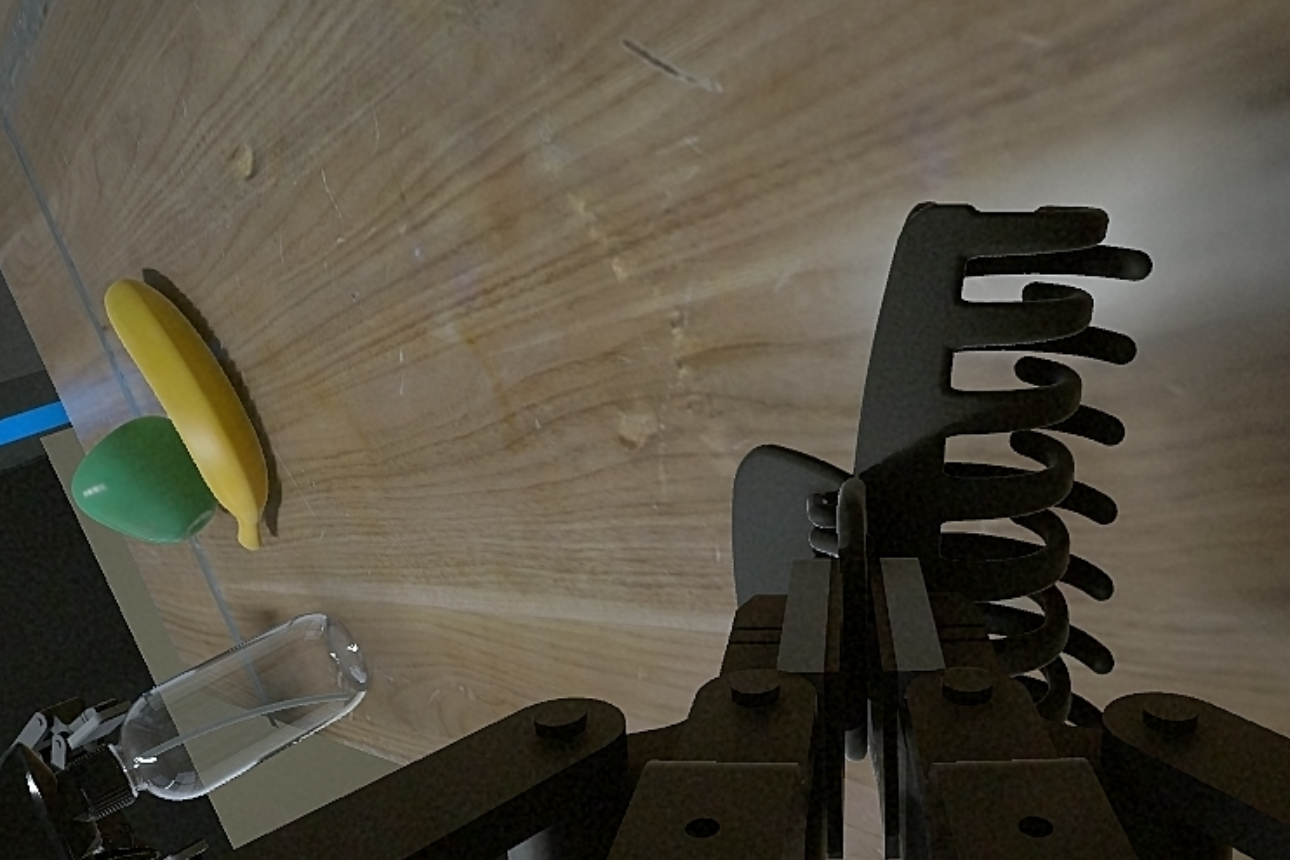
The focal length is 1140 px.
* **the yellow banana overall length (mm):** 152
